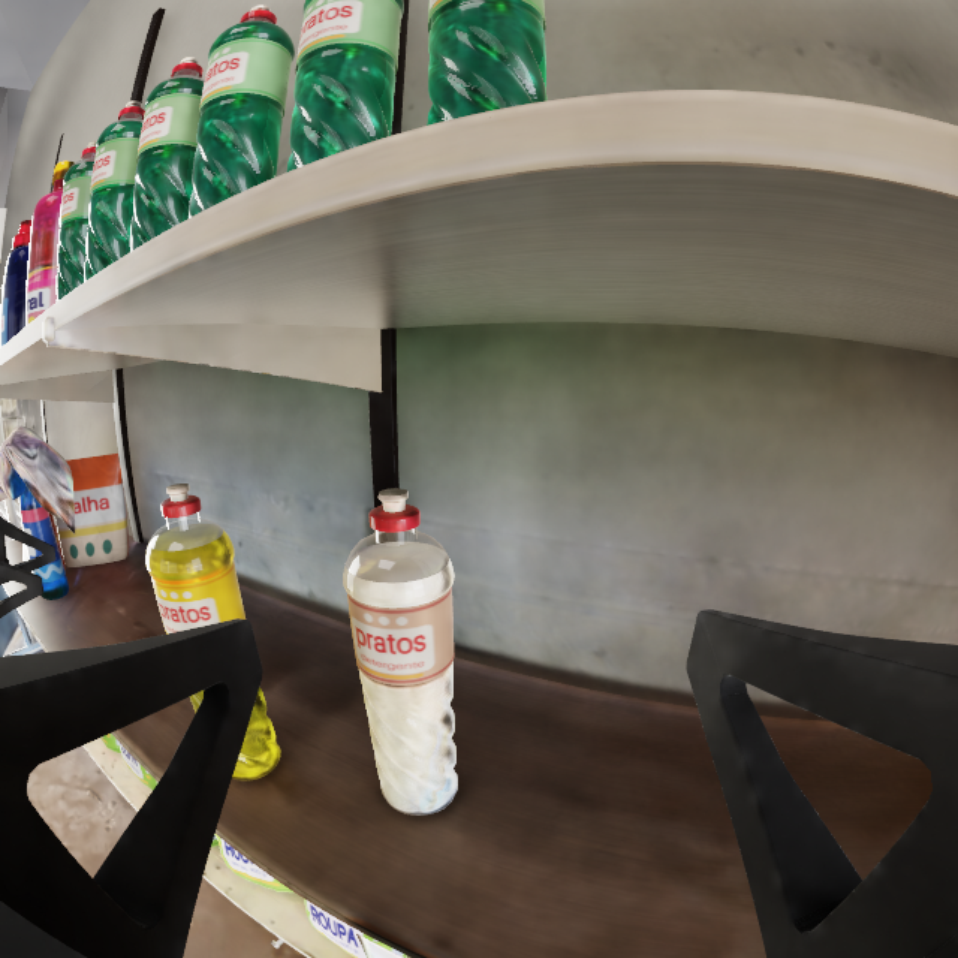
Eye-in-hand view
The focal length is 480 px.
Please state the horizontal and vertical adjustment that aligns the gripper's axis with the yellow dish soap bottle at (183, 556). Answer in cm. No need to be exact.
Left: 18cm, down: 6cm.
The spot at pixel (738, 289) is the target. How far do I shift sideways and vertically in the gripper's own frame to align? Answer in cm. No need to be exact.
Right: 11cm, up: 9cm.
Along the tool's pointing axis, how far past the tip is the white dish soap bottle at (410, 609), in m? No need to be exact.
0.14m.
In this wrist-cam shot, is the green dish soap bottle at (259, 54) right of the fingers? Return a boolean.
False
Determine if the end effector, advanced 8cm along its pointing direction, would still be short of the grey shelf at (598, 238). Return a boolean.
False
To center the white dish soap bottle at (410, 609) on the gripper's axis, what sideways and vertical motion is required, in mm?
Left: 34mm, down: 74mm.
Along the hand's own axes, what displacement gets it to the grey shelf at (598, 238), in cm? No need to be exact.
Right: 3cm, up: 9cm, forward: 5cm.
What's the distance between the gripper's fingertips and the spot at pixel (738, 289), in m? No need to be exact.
0.17m.
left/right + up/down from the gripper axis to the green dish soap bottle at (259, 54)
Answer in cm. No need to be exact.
Left: 14cm, up: 27cm.
